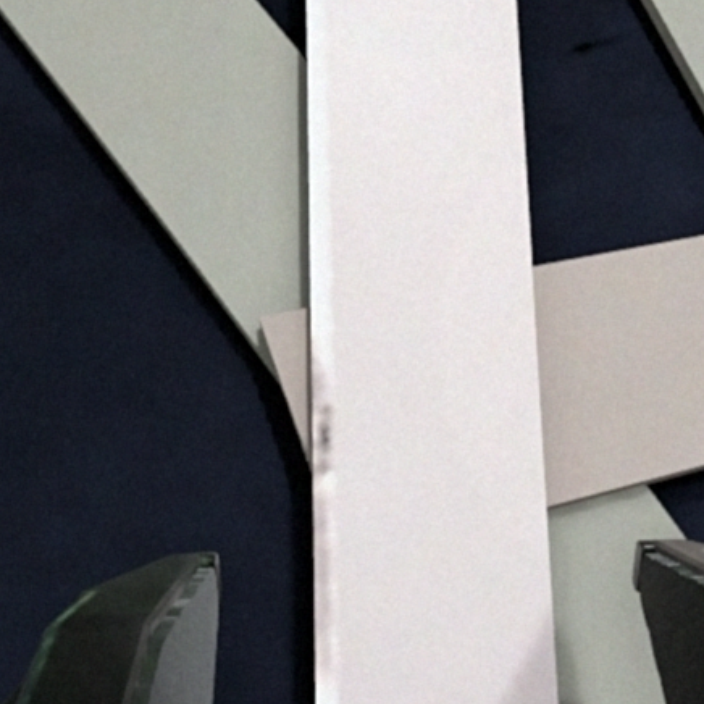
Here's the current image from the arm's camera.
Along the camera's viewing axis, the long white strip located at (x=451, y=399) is 5.0 in out.
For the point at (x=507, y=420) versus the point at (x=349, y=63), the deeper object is the point at (x=349, y=63).
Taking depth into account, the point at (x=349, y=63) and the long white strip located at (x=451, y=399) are 2.0 in apart.
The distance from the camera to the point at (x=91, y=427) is 5.4 in.
